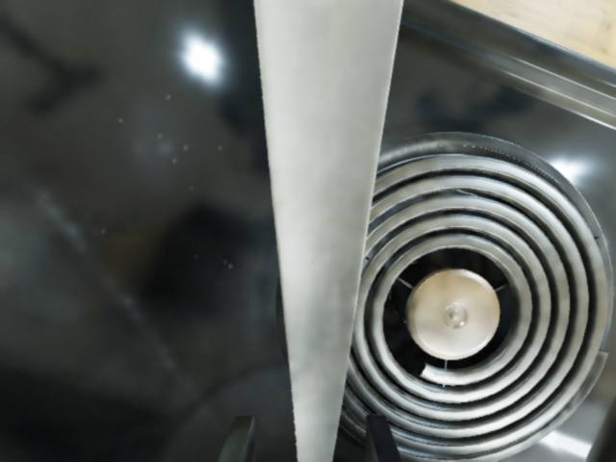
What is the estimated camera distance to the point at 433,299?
146mm

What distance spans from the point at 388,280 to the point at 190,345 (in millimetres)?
138

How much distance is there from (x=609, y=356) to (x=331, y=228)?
0.795ft

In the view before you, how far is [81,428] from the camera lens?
0.536 feet

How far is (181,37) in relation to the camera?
149 millimetres

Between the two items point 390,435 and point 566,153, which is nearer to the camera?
point 390,435

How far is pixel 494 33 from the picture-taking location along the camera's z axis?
14.1 cm

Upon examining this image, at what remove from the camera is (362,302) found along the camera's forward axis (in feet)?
0.478

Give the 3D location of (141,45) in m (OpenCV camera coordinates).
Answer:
(-0.104, -0.116, 0.149)

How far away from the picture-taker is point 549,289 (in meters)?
0.145

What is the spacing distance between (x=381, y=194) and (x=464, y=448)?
173mm

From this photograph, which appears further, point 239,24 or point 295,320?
point 239,24

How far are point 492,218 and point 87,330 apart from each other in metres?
0.298

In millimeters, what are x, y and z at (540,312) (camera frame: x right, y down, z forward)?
(143, 50, 146)

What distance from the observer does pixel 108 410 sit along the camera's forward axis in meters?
0.163

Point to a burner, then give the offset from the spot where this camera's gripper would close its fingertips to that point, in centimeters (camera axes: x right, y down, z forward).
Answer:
[561,370], offset (15.7, 0.9, 5.6)

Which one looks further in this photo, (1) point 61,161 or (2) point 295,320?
(1) point 61,161

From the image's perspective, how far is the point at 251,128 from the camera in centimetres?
15.3
